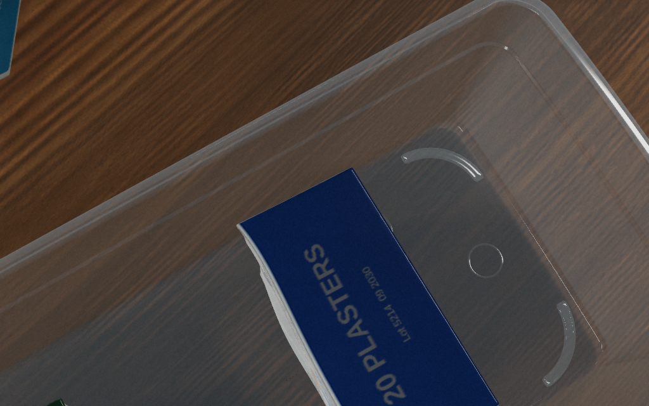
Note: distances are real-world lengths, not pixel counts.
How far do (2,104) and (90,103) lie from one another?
1.35 inches

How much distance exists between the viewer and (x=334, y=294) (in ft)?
0.842

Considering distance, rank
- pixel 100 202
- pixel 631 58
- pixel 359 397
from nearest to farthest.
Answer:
pixel 359 397 → pixel 100 202 → pixel 631 58

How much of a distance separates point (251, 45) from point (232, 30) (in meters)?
0.010

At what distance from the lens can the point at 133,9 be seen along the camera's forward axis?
1.263 feet

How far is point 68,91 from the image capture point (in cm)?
37.6

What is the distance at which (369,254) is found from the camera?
0.260 metres

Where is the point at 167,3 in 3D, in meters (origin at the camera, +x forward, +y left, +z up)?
(0.386, 0.064, 0.082)

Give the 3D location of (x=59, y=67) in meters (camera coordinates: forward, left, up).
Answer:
(0.378, 0.106, 0.054)

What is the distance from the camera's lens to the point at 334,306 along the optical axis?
25.6 cm

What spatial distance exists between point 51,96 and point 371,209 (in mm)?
171

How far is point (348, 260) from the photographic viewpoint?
25.9 centimetres

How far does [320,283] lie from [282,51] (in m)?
0.153

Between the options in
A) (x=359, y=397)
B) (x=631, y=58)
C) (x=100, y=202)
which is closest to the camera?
(x=359, y=397)

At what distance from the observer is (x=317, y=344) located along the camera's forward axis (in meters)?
0.253

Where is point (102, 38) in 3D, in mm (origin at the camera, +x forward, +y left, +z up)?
(381, 90, 66)

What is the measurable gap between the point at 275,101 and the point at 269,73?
0.040 ft

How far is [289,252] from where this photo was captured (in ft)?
0.848

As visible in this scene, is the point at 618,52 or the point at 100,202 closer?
the point at 100,202

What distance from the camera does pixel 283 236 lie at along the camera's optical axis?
10.21 inches

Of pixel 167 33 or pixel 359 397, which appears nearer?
pixel 359 397
